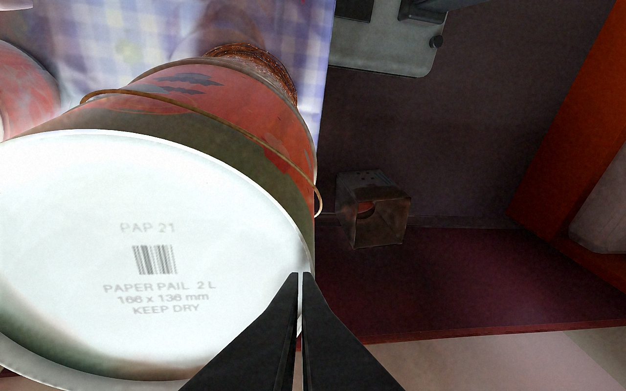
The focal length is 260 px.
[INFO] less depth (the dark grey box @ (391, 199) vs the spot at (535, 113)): the dark grey box @ (391, 199)
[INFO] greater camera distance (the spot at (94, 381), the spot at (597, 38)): the spot at (597, 38)
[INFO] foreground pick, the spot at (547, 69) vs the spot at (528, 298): the spot at (528, 298)
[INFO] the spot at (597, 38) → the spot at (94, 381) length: 7 feet
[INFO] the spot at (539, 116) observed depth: 5 feet
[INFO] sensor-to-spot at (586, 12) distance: 4 feet
